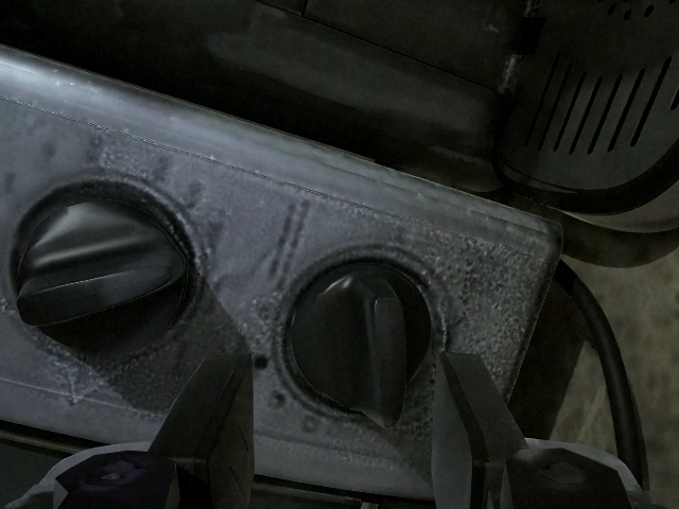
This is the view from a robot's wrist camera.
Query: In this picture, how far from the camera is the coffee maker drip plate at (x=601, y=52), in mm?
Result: 206 mm
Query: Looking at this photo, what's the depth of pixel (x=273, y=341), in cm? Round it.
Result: 17 cm
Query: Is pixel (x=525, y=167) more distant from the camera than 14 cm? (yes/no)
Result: Yes
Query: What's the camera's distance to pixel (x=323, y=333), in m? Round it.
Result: 0.16 m
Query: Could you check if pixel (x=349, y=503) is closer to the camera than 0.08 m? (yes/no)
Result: No
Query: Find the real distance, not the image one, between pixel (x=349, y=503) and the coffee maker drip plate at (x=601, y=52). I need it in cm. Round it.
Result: 14 cm
